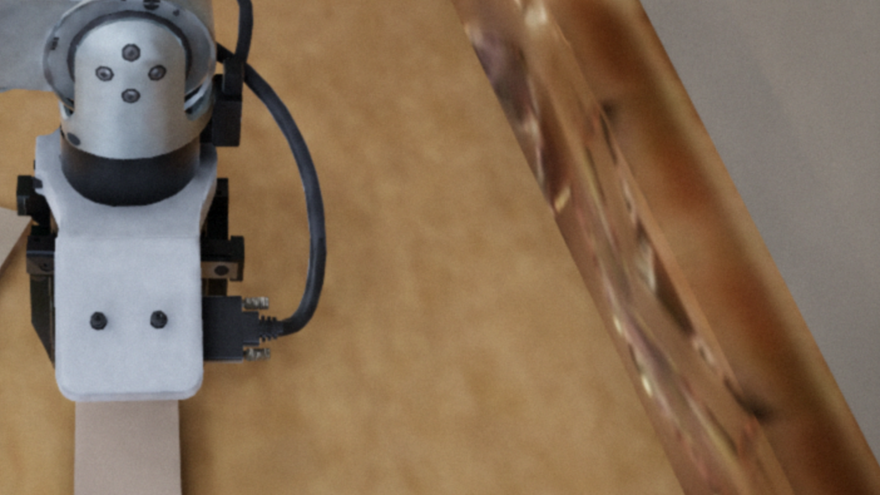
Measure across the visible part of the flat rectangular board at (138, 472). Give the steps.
Real size ≈ 4.0 cm
Edges: (74, 472), (180, 472)
Size in pixels = 180 - 74 = 106 px
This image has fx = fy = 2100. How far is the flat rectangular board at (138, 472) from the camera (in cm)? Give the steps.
Distance from the camera = focal length × real size / size in pixels = 2100 × 4.0 / 106 = 79.2 cm
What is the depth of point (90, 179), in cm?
72.2
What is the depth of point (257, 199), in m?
0.89
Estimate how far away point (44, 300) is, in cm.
78.1
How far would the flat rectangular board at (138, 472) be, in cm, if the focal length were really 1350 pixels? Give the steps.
Distance from the camera = focal length × real size / size in pixels = 1350 × 4.0 / 106 = 50.9 cm
